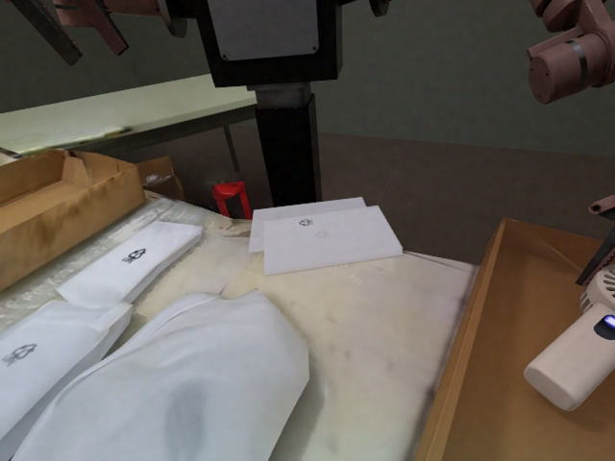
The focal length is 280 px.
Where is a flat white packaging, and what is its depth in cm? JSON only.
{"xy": [337, 214], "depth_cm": 44.8}
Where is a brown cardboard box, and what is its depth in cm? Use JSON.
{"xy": [47, 214], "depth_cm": 41.2}
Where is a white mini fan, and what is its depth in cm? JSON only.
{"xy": [560, 376], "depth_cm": 19.7}
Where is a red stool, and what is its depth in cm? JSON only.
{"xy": [225, 191], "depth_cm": 128.6}
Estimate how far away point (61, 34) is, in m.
0.27
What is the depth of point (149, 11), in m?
0.62
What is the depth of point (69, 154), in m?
0.61
